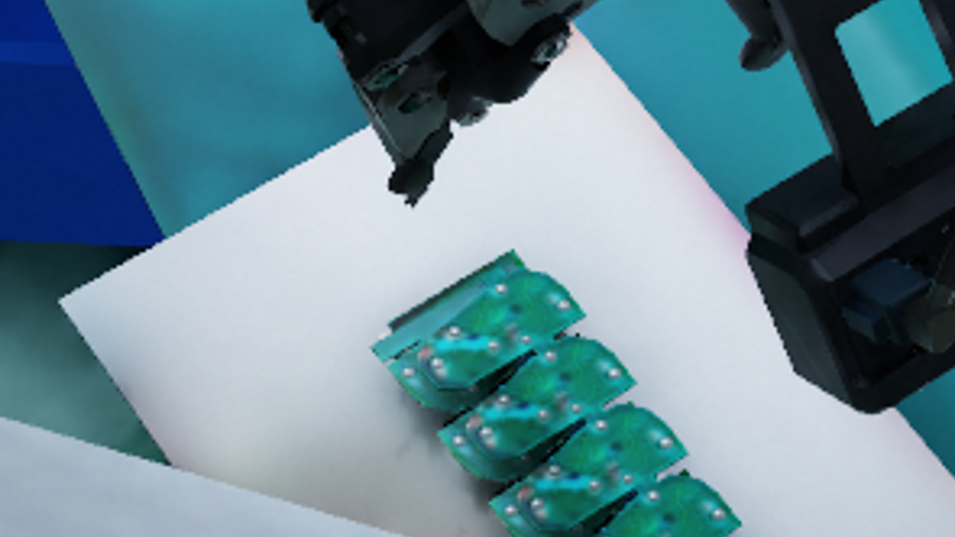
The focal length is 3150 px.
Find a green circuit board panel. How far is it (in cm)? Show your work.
Position in the image: (681, 532)
Edge pixels: (537, 532), (672, 430)
Size in pixels = sqrt((672 - 537)^2 + (532 - 430)^2) = 169 px
Real size ≈ 3.8 cm
Depth = focal length * real size / size in pixels = 3150 * 3.8 / 169 = 70.8 cm
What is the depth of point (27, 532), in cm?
14.6
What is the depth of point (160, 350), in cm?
71.5
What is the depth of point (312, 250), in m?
0.731
